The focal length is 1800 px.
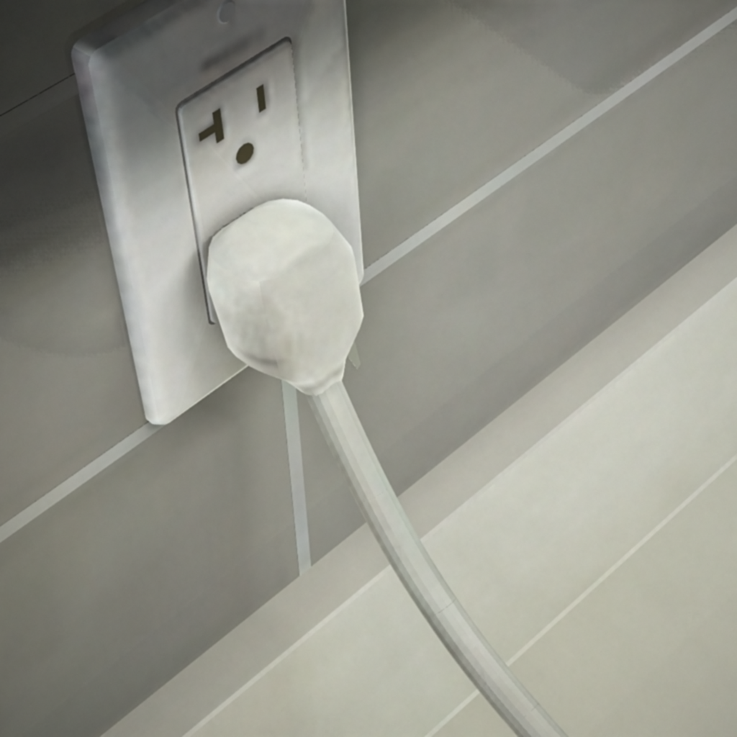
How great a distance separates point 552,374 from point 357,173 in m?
0.160

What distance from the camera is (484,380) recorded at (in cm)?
55.8

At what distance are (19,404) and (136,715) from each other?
0.444 feet

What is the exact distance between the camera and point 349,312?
419 mm

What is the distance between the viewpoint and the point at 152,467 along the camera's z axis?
45.1 centimetres

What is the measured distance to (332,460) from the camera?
0.515 meters

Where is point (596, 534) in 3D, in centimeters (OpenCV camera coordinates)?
(8.1, 5.9, 64.1)

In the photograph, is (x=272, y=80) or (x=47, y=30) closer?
(x=47, y=30)

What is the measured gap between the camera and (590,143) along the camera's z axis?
53.1cm

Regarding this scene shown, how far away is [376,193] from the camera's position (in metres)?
0.463

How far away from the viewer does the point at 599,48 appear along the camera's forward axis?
50.8 cm

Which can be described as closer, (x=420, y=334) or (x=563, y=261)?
(x=420, y=334)

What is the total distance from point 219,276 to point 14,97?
0.069m

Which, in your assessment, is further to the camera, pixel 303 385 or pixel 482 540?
pixel 482 540

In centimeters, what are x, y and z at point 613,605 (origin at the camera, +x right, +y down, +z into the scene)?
(9.0, 8.7, 65.7)

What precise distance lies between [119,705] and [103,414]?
0.109 m

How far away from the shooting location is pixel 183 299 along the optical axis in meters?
0.417
